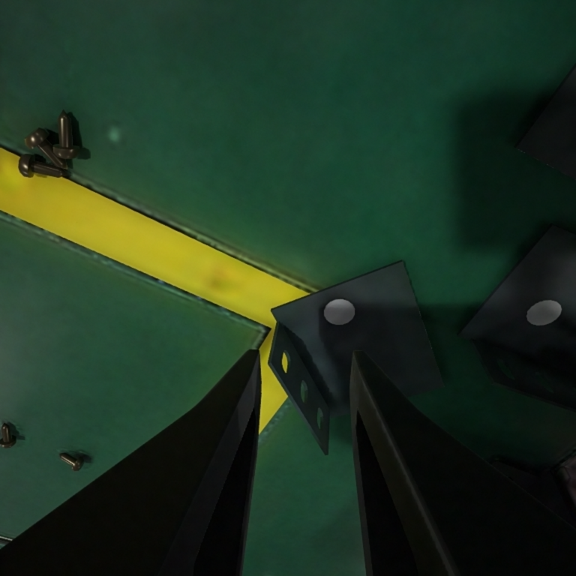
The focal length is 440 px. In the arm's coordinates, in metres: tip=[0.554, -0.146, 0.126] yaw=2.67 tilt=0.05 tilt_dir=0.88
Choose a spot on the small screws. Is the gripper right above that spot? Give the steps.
Small screws: pixel (28, 159)
Spot straight below the gripper: (307, 274)
Offset right in the picture ≈ -0.081 m
Offset up in the picture ≈ 0.040 m
Picture right, in the arm's axes = (cos(yaw), sin(yaw)) = (cos(2.67), sin(2.67)) = (-0.891, 0.454)
Picture up, in the arm's axes = (-sin(yaw), cos(yaw)) = (-0.454, -0.891)
Move = offset right · picture right + offset up · picture up = -0.081 · (-0.891, 0.454) + 0.040 · (-0.454, -0.891) = (0.054, -0.072) m
New position = tip + move = (0.554, -0.146) + (0.054, -0.072) = (0.608, -0.218) m
Length of the move = √(0.054² + (-0.072)²) = 0.090 m
Lined up (within 0.02 m)? 0.090 ≥ 0.02, so no
